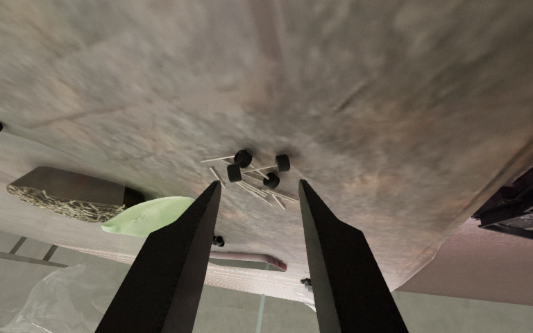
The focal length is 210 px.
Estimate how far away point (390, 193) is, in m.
0.118
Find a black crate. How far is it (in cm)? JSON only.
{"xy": [490, 223], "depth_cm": 128.1}
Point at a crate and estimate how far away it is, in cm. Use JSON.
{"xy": [527, 184], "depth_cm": 110.1}
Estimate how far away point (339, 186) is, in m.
0.121
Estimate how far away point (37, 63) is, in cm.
8.2
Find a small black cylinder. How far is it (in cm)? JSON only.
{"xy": [281, 166], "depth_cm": 9.6}
